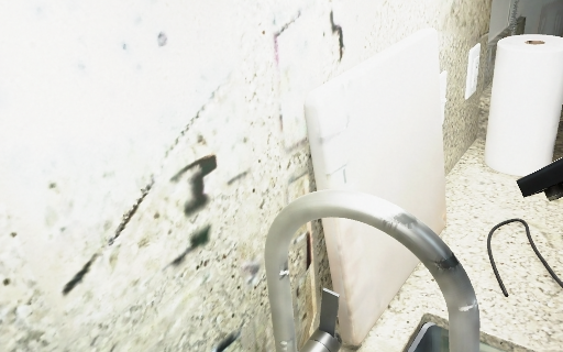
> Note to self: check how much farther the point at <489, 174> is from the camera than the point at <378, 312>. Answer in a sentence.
The gap is 382 millimeters.
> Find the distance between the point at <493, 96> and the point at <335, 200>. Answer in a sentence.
That's roughly 836 millimeters.
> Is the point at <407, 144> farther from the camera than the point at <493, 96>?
no
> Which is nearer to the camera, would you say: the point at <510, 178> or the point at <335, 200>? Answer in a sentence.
I'd say the point at <335, 200>.
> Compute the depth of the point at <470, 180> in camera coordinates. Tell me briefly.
Depth: 1132 millimeters.
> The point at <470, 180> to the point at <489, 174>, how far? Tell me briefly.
About 58 millimeters.
